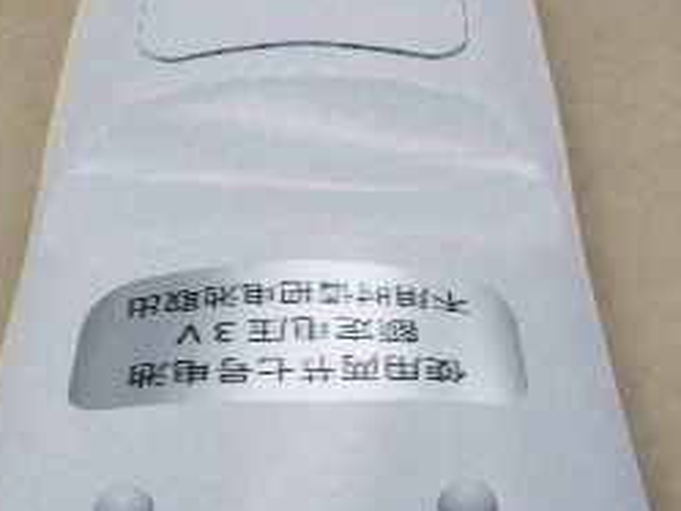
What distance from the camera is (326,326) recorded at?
3.51 inches

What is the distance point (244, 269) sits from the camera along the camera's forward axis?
0.093 meters

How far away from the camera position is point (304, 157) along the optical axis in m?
0.110

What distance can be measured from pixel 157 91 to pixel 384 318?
32 millimetres

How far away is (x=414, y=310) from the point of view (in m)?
0.091

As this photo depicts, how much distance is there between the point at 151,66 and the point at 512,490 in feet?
0.168

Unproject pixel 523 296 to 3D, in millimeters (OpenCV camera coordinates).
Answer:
(12, 3, 95)

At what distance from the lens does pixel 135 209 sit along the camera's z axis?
0.350 feet

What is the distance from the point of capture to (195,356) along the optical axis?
0.287ft

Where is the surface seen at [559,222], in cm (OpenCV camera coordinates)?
(1.6, -0.2, 10.6)

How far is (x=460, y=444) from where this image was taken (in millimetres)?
83

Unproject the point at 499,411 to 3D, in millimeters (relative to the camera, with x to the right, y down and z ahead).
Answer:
(9, 9, 85)

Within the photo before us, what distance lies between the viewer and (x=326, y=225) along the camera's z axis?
0.336ft

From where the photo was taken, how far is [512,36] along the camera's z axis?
124mm
